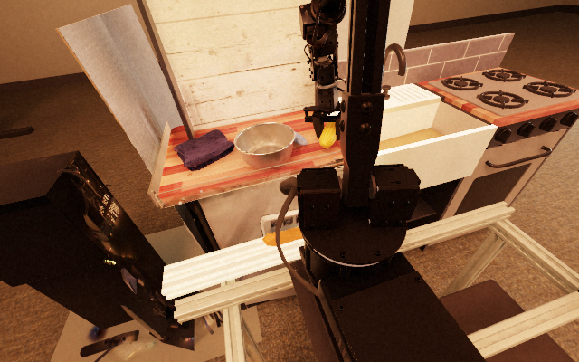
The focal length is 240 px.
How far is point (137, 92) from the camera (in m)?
0.566
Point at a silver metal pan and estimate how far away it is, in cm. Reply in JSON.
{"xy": [261, 147], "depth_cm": 51.2}
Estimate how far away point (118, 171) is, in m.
1.400
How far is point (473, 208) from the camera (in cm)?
78.2
